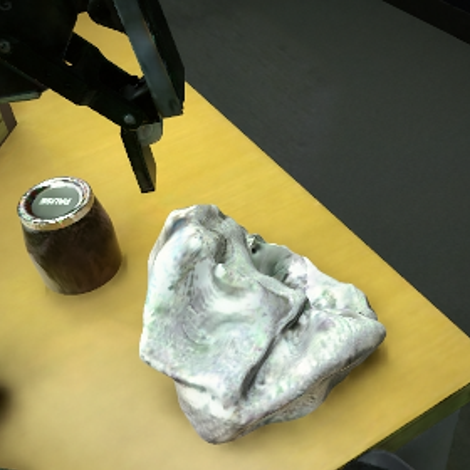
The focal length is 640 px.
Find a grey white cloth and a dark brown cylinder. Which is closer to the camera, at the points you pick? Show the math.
Grey white cloth: pixel (230, 334), depth: about 40.8 cm
Dark brown cylinder: pixel (62, 230), depth: about 46.1 cm
Comparison: 40.8 < 46.1
Answer: grey white cloth
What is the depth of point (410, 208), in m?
1.651
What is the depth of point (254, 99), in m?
2.084
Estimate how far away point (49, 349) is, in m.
0.467
